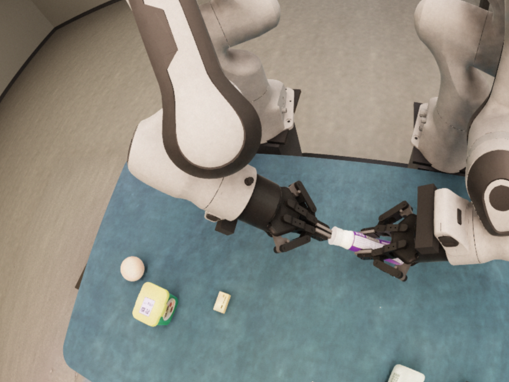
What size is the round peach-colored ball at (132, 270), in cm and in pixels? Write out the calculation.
Real span ≈ 6.1 cm
Edges: (132, 256), (132, 281)
Apparent span = 281 − 256 = 25 px
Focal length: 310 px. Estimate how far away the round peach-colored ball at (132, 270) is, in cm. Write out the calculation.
Distance = focal length × real span ÷ apparent span = 310 × 6.1 ÷ 25 = 75.6 cm
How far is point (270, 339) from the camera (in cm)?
60.0
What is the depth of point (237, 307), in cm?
64.8
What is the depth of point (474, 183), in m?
0.269
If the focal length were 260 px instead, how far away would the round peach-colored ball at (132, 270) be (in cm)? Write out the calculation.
Distance = focal length × real span ÷ apparent span = 260 × 6.1 ÷ 25 = 63.4 cm
